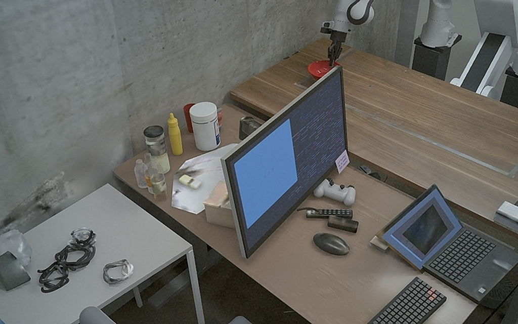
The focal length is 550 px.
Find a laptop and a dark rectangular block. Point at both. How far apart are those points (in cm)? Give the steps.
Laptop: at (431, 229), depth ≈ 188.0 cm
Dark rectangular block: at (349, 228), depth ≈ 194.5 cm
Offset in the image plane ≈ 27.0 cm
Depth offset = 194.5 − 188.0 = 6.5 cm
Distance = √(offset in the image plane² + depth offset²) = √(27.0² + 6.5²) = 27.8 cm
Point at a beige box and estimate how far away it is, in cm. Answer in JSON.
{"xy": [224, 219], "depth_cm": 197.8}
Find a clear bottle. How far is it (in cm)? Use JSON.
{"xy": [160, 185], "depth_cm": 206.5}
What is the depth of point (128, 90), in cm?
220.7
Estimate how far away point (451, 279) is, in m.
1.760
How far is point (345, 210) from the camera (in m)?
2.016
